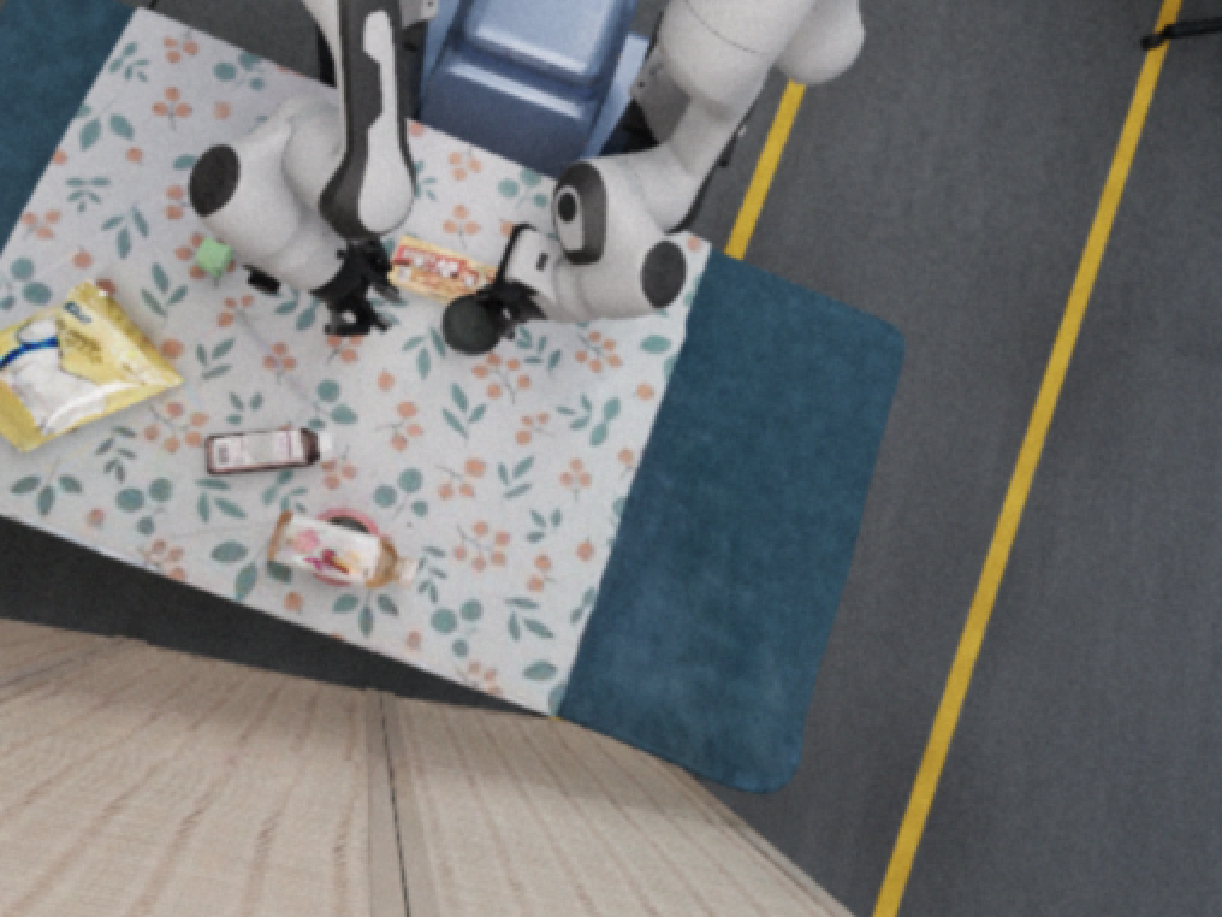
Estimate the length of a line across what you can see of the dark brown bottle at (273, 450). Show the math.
Physical size ≈ 14.2 cm
Endpoints: (207, 456), (319, 446)
Size in the image = sqrt((319 - 207)^2 + (456 - 446)^2) = 112 px
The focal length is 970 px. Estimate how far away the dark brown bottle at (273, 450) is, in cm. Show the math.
Distance = focal length * physical size / size in the image = 970 * 14.2 / 112 = 123.0 cm
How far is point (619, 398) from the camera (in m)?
1.39
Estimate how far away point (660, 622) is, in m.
1.34
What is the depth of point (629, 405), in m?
1.39
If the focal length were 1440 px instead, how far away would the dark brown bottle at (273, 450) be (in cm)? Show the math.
Distance = focal length * physical size / size in the image = 1440 * 14.2 / 112 = 182.6 cm
